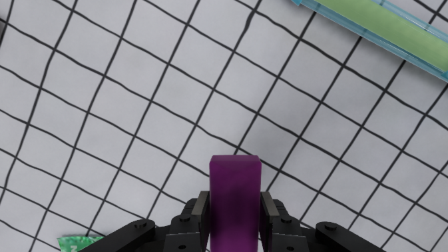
Compute the x-y correction (tool frame, no approach) needed to point the gripper at the blue toy at 365,15. In mm, please.
=> Right by 102 millimeters and up by 132 millimeters.
Estimate depth: the blue toy at 365,15. In mm, please.
=> 188 millimeters.
